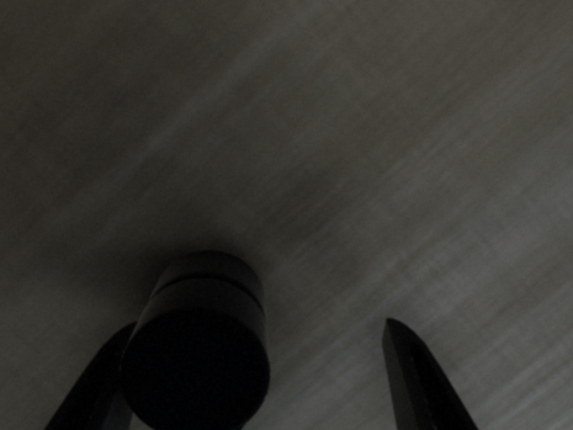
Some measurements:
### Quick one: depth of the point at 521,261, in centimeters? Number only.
13.5

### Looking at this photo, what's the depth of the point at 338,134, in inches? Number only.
4.8

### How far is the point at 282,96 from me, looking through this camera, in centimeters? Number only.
11.8

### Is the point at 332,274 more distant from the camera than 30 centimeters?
no

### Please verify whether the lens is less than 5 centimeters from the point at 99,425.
no

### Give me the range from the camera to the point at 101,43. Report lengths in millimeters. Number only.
112

